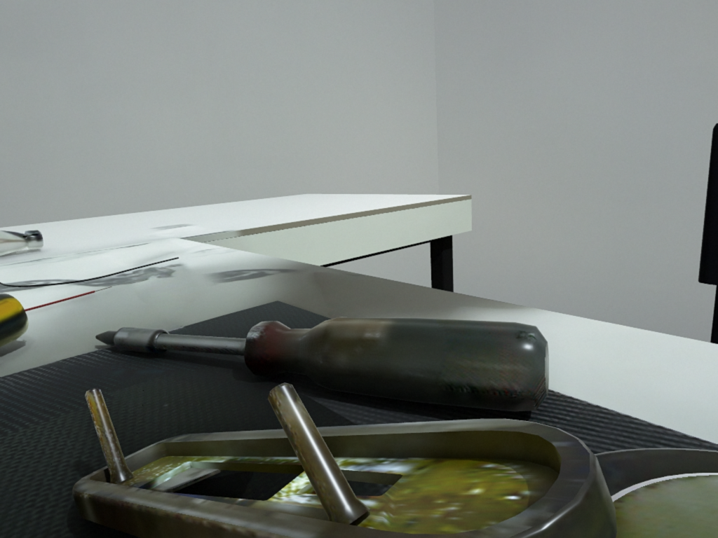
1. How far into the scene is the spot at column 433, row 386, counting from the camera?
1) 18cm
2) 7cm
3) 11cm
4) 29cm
3
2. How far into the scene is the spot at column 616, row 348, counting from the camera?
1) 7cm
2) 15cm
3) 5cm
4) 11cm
2
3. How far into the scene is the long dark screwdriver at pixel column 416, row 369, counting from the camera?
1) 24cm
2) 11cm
2
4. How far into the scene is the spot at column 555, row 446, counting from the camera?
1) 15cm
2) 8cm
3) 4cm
3
